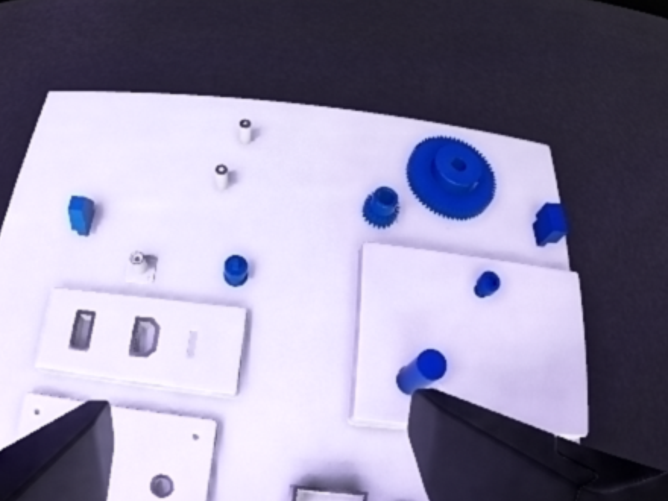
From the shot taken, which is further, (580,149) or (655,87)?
(655,87)

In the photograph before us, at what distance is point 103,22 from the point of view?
41.6 cm

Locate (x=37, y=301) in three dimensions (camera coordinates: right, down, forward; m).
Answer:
(-0.177, 0.029, 0.298)

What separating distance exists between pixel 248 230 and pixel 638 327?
0.938ft

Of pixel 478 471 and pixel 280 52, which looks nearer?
pixel 478 471

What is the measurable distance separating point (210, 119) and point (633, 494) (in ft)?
1.188

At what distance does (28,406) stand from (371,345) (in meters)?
0.195

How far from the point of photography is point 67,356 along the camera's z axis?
27.9 cm

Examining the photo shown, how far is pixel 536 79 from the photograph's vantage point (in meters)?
0.454

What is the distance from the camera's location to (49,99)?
0.365m

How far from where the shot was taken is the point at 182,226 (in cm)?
33.4

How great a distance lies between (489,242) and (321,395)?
15.4 centimetres

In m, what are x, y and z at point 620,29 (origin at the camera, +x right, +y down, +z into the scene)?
(0.318, -0.237, 0.521)

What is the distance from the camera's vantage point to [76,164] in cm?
34.3

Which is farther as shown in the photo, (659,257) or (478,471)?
(659,257)

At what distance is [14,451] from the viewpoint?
0.066 meters

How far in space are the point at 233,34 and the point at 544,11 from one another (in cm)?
31.3

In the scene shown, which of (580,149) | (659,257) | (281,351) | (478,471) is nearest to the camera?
(478,471)

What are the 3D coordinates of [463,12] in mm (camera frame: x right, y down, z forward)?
(128, -217, 479)

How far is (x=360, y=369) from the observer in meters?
0.299

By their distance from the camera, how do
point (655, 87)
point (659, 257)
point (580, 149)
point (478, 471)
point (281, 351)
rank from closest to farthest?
point (478, 471), point (281, 351), point (659, 257), point (580, 149), point (655, 87)

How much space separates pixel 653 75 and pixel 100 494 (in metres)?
0.603

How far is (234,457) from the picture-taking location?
0.280 metres
